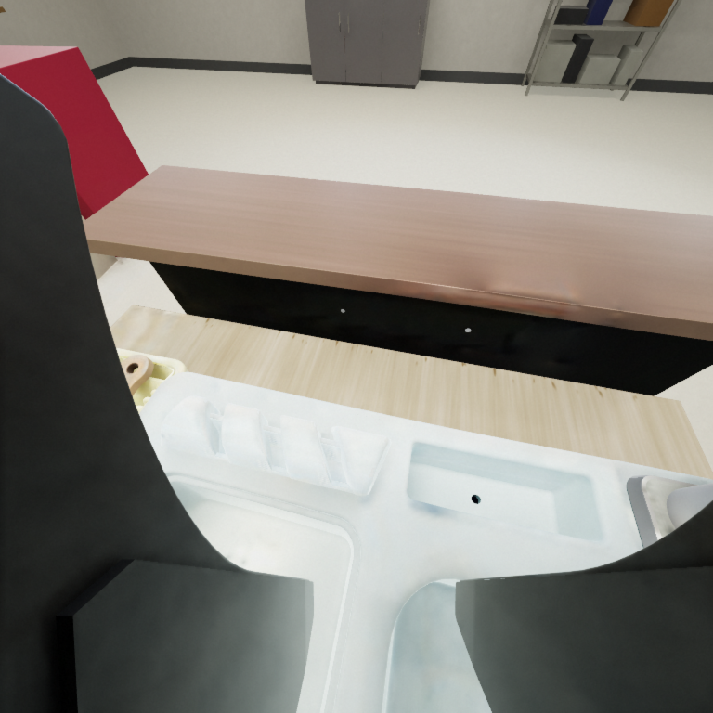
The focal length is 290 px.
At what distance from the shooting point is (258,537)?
0.599 feet

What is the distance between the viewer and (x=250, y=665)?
0.136 feet

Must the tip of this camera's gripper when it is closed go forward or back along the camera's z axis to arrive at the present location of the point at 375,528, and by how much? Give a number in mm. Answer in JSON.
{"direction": "forward", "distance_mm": 49}

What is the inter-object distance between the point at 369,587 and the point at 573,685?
4.00 inches

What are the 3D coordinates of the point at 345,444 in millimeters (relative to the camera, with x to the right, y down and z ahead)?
(-5, 44, 143)

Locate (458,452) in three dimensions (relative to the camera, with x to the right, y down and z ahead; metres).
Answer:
(0.058, 0.055, 0.163)

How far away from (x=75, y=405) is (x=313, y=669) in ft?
0.680

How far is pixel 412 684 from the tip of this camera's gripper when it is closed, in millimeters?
113

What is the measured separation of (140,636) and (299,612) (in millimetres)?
62

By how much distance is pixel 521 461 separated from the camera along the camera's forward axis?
157 millimetres

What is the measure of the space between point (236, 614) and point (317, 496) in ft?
0.382

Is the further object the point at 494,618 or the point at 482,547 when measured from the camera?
the point at 482,547

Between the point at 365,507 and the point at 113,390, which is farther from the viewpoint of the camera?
the point at 365,507

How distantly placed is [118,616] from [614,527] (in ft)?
0.640

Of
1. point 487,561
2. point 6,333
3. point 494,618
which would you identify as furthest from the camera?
point 487,561

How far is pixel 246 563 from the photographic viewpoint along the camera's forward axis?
0.574 feet

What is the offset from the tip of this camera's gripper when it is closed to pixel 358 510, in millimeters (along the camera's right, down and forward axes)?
(-8, 2, 54)

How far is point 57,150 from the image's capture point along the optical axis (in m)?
0.017

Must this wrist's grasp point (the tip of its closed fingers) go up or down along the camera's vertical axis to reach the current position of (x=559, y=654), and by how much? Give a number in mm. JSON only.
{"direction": "up", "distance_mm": 28}

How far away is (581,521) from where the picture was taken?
152 mm

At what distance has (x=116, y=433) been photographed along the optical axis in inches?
0.82

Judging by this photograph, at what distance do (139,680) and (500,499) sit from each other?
202 millimetres

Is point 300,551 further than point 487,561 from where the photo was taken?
Yes

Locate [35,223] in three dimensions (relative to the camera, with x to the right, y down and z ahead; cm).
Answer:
(-1.8, -0.7, 1.6)

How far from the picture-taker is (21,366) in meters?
0.015

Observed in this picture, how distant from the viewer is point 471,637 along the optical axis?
77mm

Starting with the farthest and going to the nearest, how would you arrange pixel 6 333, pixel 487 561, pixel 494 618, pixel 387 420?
pixel 387 420 → pixel 487 561 → pixel 494 618 → pixel 6 333
